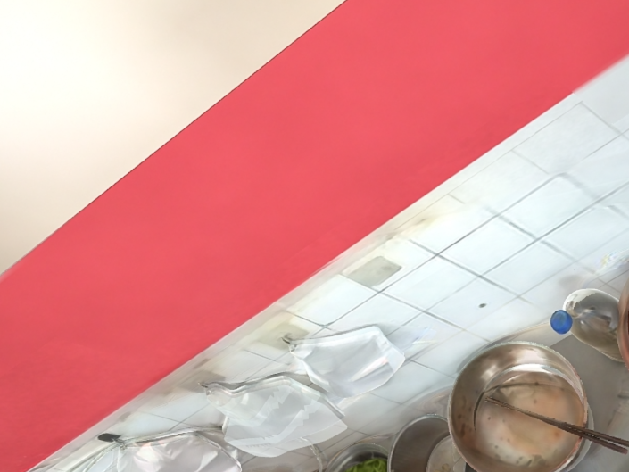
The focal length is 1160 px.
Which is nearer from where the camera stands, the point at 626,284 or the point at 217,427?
the point at 626,284

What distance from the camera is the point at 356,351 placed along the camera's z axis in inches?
69.91

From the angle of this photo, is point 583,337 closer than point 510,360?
Yes

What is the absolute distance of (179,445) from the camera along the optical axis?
6.328 ft

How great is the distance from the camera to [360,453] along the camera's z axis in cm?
212.2

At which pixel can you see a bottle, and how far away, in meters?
(583,320), 1.739 meters

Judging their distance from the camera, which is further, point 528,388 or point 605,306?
point 528,388

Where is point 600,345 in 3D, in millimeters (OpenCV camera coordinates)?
(441, 170, 1778)

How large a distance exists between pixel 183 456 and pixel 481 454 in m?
0.494

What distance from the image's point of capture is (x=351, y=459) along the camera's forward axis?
2.133 meters

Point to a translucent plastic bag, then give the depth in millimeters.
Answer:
[293,418], 1852 millimeters

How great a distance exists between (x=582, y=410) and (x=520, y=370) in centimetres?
12.7

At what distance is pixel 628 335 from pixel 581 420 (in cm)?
17.9

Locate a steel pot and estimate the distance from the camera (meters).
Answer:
(426, 448), 2.045 meters

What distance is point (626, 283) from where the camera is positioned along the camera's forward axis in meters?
1.764

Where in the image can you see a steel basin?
[534,368]

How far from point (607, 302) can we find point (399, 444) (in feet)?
1.530

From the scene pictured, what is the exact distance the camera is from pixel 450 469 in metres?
2.016

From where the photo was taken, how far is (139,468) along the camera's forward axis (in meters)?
1.957

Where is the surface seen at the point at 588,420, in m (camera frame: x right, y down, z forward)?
(0.427, 0.288, 1.794)

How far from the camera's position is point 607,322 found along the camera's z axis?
1.741 meters
